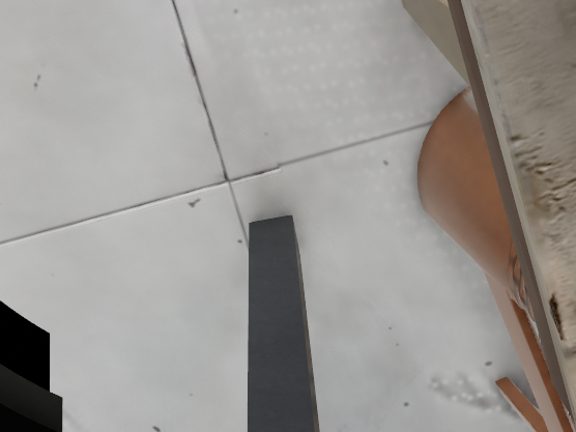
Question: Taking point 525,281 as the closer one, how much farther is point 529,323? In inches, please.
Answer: by 17.2 in

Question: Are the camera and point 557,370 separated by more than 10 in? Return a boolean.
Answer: true

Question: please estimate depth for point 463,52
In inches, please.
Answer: 15.3 in, roughly.

